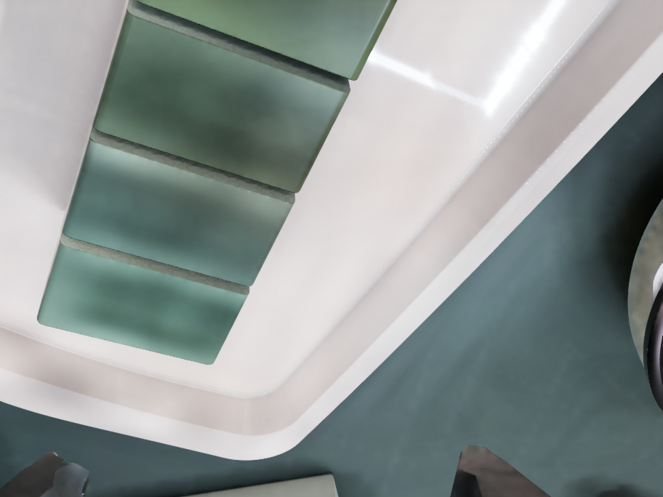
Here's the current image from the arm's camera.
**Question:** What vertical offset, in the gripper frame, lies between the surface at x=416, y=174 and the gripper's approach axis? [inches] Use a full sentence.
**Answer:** To bring the jaws onto the surface at x=416, y=174 vertically in the wrist view, the gripper should travel 1.5 inches up.

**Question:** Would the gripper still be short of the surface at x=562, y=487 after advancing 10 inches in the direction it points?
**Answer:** Nope

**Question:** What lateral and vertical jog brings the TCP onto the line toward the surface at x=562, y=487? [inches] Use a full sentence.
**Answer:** To center the surface at x=562, y=487 on the tool axis, the gripper moves 3.8 inches right and 3.3 inches down.

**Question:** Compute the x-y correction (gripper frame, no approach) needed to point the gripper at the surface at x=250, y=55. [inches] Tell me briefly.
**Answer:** You'd move 0.1 inches left and 2.8 inches up.

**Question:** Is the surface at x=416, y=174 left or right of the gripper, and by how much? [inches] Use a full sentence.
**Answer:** The lateral offset of the surface at x=416, y=174 from the gripper fingertips is 1.3 inches right.

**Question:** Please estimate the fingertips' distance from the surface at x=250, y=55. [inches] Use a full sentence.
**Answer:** The surface at x=250, y=55 is located 2.9 inches from the end effector's fingertips.

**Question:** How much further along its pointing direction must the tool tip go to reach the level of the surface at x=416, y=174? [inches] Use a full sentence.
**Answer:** The forward offset of the surface at x=416, y=174 from the gripper's fingertips along the gripper's axis is 2.5 inches.

